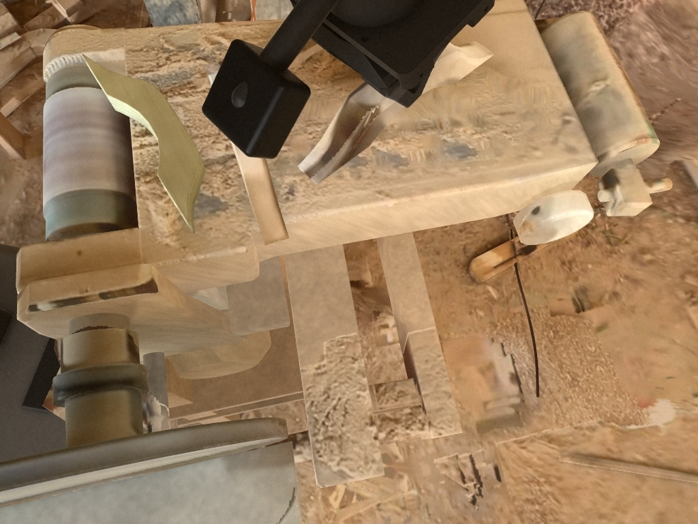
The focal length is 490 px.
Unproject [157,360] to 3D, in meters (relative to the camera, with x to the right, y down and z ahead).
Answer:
(-0.202, 0.104, 0.511)

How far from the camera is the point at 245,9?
1501mm

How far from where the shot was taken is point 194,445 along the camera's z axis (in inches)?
10.49

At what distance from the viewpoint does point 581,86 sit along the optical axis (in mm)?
483

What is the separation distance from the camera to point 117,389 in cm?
35.1

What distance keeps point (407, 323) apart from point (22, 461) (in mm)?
444

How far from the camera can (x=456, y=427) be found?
0.57 metres

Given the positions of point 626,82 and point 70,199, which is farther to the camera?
point 626,82

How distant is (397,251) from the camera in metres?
0.65

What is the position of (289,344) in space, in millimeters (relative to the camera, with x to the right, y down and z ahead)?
(-89, 122, 721)

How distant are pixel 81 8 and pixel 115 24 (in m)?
0.11

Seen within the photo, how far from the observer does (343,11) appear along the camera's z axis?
9.17 inches

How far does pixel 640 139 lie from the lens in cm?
45.0

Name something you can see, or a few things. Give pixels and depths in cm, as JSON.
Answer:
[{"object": "thin stick", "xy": [612, 467], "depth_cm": 120.4}, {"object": "long dark cord", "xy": [523, 297], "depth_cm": 134.5}]

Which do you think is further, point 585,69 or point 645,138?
point 585,69

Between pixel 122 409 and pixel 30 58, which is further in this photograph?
pixel 30 58

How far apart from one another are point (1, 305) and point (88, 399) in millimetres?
904

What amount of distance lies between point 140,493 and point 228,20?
1.46 metres
